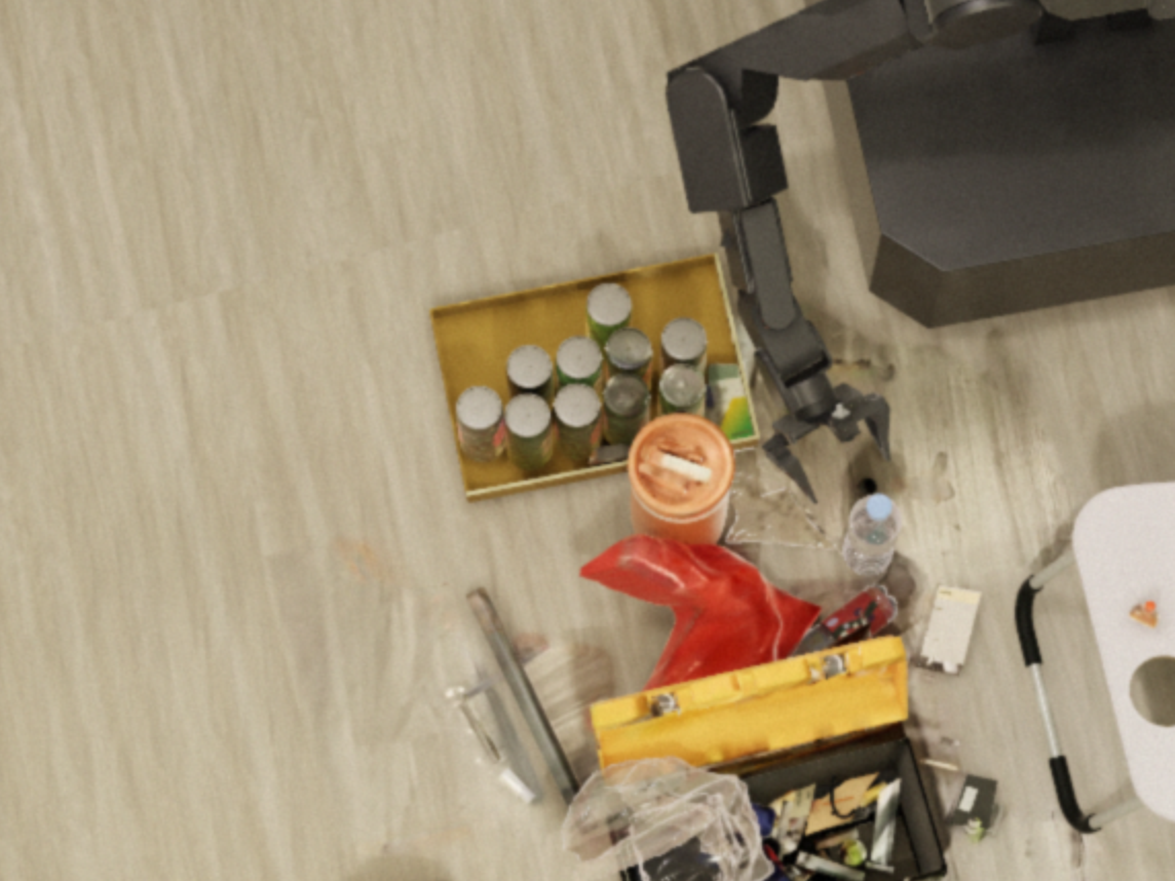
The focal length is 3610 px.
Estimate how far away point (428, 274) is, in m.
4.526
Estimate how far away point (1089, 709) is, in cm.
433.7
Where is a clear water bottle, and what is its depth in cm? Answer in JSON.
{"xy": [867, 559], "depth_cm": 431.9}
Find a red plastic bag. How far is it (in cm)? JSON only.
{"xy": [722, 613], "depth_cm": 427.5}
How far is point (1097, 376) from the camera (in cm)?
447.1
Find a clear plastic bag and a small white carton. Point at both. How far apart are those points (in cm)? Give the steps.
Clear plastic bag: pixel (662, 822), depth ≈ 400.2 cm
Small white carton: pixel (958, 602), depth ≈ 436.5 cm
Difference in the image plane ≈ 42.8 cm
Depth difference = 436.5 - 400.2 = 36.3 cm
Total distance = √(difference in the image plane² + depth difference²) = √(42.8² + 36.3²) = 56.1 cm
